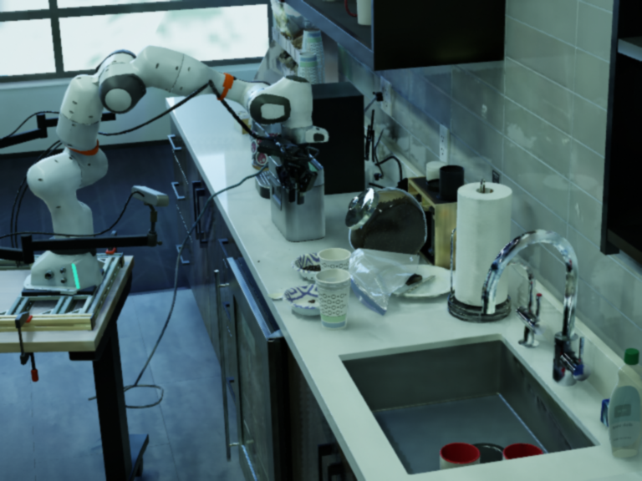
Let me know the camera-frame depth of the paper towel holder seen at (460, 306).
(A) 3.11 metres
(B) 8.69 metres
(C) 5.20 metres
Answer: A
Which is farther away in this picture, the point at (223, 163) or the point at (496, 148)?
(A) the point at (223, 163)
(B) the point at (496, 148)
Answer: A
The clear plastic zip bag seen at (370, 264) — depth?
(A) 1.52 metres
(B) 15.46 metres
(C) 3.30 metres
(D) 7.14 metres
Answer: C
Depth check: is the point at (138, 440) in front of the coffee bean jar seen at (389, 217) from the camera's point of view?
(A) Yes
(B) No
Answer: B
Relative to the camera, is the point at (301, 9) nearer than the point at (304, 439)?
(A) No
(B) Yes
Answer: A
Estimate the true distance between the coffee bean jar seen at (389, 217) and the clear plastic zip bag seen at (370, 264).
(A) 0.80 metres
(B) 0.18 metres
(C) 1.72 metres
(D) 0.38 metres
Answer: B
